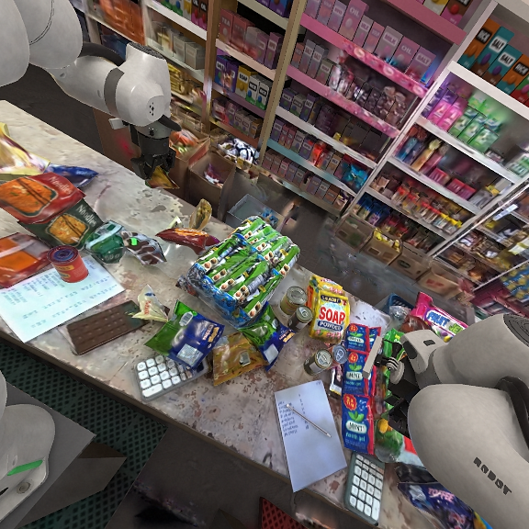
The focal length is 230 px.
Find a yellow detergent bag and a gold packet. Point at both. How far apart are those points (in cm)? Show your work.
Yellow detergent bag: pixel (328, 320), depth ≈ 72.2 cm
Gold packet: pixel (231, 350), depth ≈ 60.0 cm
Gap in the image plane ≈ 26.7 cm
Depth gap = 72.2 − 60.0 = 12.2 cm
Total distance = √(gap in the image plane² + depth gap²) = √(26.7² + 12.2²) = 29.4 cm
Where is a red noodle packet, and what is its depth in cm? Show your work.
Pixel: (46, 189)
Edge pixels: (26, 176), (43, 223)
Apparent span = √((43 − 26)² + (223 − 176)²) = 50 px
True span ≈ 12.9 cm
Depth = focal length × true span / apparent span = 230 × 12.9 / 50 = 59.3 cm
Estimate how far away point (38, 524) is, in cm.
90.9
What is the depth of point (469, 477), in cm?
19.4
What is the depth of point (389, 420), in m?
0.453
